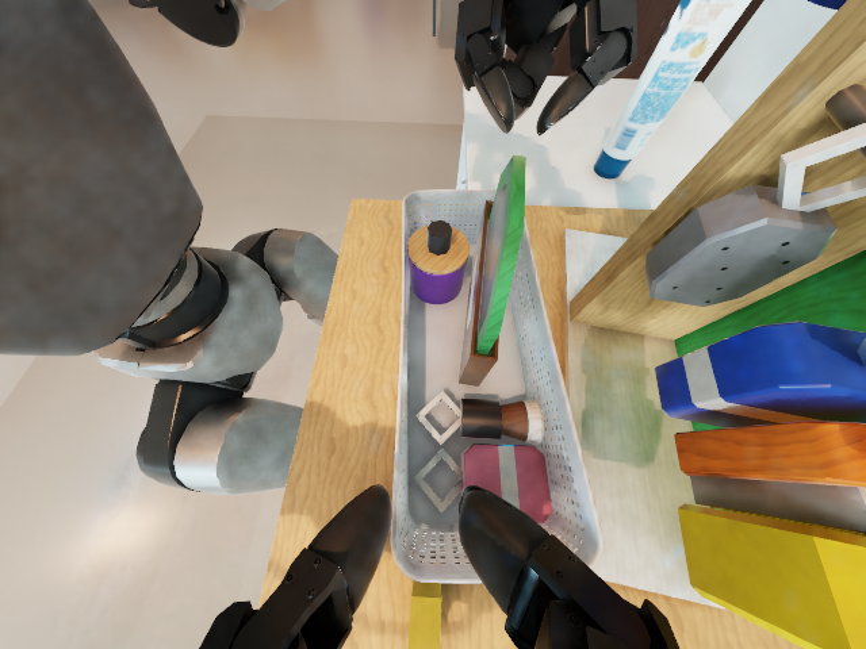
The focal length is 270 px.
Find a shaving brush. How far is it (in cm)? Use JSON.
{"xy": [478, 425], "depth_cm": 17.5}
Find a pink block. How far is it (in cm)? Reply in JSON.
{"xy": [528, 483], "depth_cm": 16.6}
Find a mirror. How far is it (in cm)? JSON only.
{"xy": [513, 223], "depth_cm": 11.9}
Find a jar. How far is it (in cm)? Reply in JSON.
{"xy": [433, 257], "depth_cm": 20.6}
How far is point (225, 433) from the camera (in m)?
0.254
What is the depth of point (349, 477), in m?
0.185
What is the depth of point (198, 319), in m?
0.234
